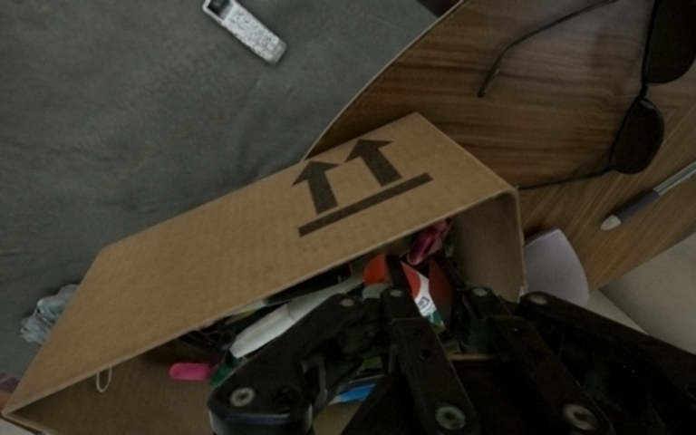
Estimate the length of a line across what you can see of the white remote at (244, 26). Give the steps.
Actual span ≈ 4.6 cm
Opposite edges: (236, 37), (253, 16)
Span in the image = √((253 − 236)² + (37 − 16)²) = 27 px
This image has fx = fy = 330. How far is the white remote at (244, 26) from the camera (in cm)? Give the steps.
Depth = focal length × actual span ÷ span in the image = 330 × 4.6 ÷ 27 = 56.2 cm
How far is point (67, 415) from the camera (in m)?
0.155
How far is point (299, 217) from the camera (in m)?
0.167
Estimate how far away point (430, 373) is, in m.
0.077
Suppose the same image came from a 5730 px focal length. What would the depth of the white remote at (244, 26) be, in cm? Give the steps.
Depth = focal length × actual span ÷ span in the image = 5730 × 4.6 ÷ 27 = 976.2 cm
